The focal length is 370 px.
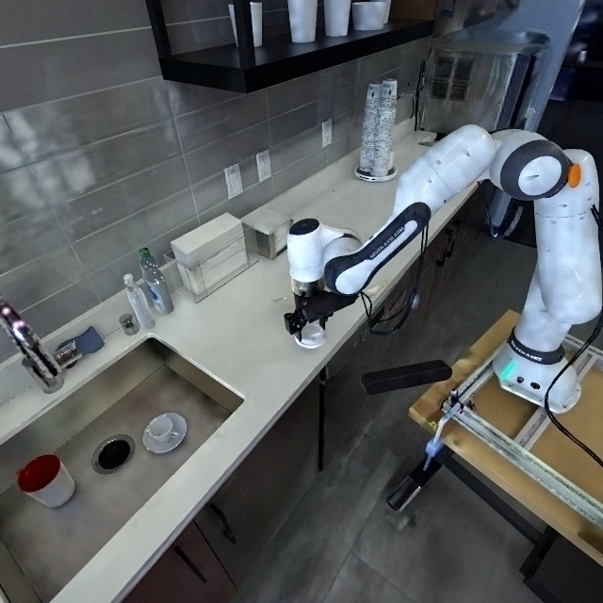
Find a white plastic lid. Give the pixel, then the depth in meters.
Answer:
(315,336), 1.044 meters

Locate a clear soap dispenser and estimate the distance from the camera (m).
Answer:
(139, 301), 1.080 m

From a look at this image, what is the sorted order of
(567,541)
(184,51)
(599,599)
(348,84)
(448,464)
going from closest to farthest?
(184,51) → (599,599) → (567,541) → (448,464) → (348,84)

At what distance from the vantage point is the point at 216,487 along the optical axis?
32.00 inches

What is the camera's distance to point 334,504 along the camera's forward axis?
1.556 meters

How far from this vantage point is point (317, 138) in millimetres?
1651

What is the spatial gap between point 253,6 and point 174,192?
545 mm

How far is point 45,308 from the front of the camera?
0.968 metres

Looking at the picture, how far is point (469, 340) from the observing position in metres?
2.215

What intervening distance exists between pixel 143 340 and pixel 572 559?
1571mm

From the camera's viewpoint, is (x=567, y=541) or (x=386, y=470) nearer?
(x=567, y=541)

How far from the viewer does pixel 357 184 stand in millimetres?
1880

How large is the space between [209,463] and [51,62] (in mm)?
926

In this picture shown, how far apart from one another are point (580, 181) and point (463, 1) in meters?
1.380

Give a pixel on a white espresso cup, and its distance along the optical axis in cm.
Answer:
[164, 429], 107.2 cm

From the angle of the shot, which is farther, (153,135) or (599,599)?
(599,599)

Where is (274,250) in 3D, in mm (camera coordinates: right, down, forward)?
(-101, -193, 1386)

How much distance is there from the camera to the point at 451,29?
5.222 feet

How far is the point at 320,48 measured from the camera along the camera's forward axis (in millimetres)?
999

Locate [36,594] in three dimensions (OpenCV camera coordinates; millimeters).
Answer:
(-570, 631, 794)
